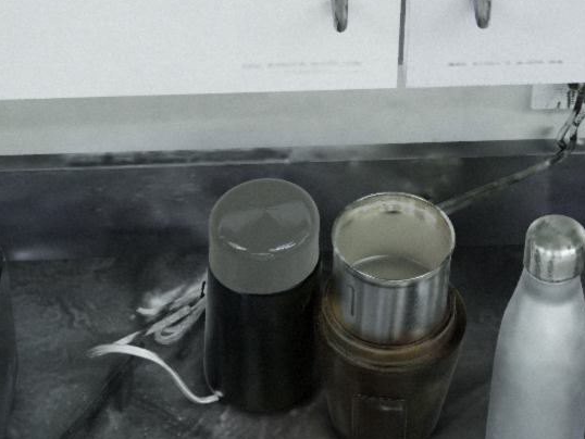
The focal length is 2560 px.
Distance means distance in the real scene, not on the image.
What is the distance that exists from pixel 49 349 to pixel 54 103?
0.635ft

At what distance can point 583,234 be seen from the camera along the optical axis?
1735 mm

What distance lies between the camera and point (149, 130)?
2005 millimetres

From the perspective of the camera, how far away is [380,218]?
186.7 centimetres

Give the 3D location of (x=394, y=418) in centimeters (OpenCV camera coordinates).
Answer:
(7.5, 14.7, 188.9)

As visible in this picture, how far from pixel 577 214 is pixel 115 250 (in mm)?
375

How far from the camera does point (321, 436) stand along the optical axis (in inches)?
76.67

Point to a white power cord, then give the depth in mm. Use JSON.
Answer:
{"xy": [181, 315], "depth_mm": 2001}

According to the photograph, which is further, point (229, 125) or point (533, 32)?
point (229, 125)

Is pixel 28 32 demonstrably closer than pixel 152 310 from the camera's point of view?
Yes

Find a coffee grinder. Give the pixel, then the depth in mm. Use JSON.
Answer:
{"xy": [364, 405], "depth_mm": 1880}

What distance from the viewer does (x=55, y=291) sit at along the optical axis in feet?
6.731

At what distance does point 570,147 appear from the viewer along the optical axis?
1954mm

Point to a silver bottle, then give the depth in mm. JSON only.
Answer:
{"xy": [551, 418], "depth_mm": 1819}

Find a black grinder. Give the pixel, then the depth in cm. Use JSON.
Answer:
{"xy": [276, 346], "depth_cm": 191.3}

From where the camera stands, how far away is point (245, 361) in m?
1.925

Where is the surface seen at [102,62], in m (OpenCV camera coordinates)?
(-0.113, -0.093, 1.523)

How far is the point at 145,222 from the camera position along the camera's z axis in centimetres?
205.2

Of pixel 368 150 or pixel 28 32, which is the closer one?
pixel 28 32

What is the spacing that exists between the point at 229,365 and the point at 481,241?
0.882 ft

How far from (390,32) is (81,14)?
0.183m
